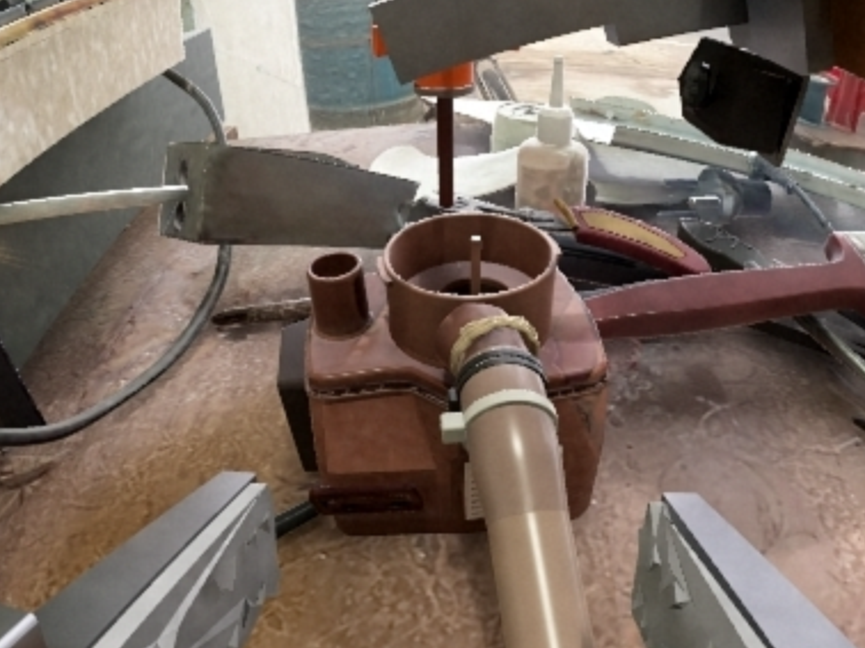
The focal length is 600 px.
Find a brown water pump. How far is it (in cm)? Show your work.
Pixel: (362, 337)
Endpoints: (279, 397), (603, 353)
Size in the image = √((603 − 279)² + (397 − 353)²) = 327 px
True size ≈ 9.1 cm
Depth = focal length × true size ÷ size in the image = 600 × 9.1 ÷ 327 = 16.7 cm
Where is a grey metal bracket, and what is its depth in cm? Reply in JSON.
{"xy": [307, 191], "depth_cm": 22.4}
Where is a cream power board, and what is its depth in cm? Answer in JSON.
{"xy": [26, 81], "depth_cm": 14.3}
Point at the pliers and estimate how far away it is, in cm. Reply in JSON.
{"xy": [651, 248], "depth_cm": 24.5}
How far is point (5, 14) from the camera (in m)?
0.14
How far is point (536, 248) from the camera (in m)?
0.16
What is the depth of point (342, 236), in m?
0.24
